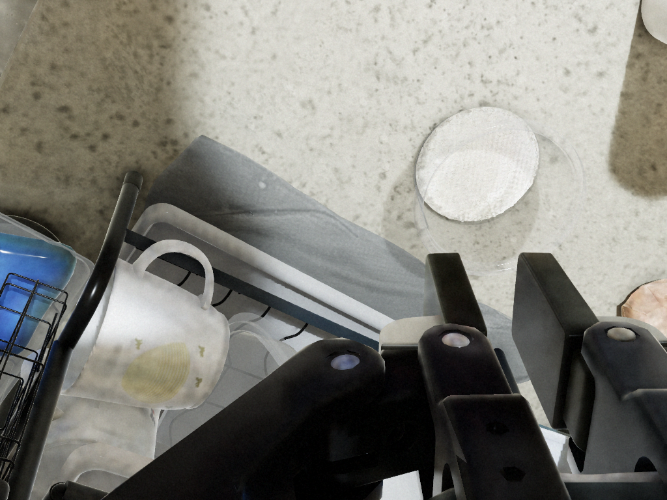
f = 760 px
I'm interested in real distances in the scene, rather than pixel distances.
> Calculate the distance from the spot at pixel (484, 478) to the spot at pixel (607, 93).
approx. 61.9 cm
> Check the photo: how much farther is the round flat disc at (456, 173) than the white mug at (158, 318)?
approx. 11.2 cm
> Is the spot at pixel (42, 37) farther from the camera than the spot at pixel (484, 478), or is it the other way around?
the spot at pixel (42, 37)
> Distance of the clear plastic food container at (535, 226) from the lens?
approx. 65.1 cm
> what is distance of the spot at pixel (607, 93) to the camera
approx. 64.6 cm
> depth from camera for the spot at pixel (233, 83)
approx. 60.5 cm
